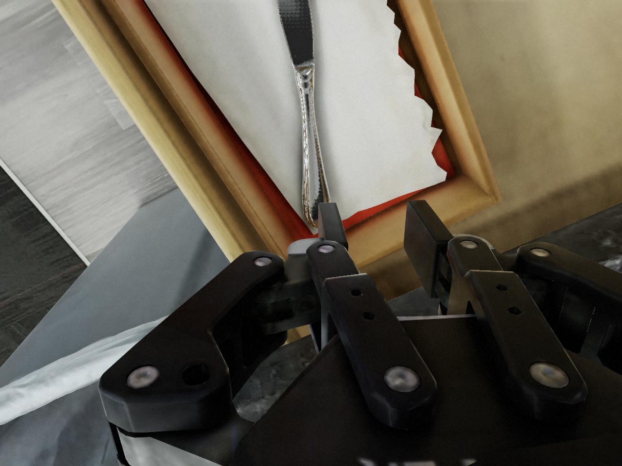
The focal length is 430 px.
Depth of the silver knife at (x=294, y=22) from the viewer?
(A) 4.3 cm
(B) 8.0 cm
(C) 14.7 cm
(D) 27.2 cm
D

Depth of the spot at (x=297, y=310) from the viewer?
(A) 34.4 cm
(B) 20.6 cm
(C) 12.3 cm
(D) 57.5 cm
C

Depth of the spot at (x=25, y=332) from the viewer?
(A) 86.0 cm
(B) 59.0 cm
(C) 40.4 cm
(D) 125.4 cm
D

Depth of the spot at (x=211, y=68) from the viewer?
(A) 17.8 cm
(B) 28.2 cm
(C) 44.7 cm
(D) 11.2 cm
B

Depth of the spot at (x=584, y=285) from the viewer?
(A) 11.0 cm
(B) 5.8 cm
A

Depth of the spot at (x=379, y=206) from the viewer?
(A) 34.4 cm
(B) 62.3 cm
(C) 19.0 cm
A

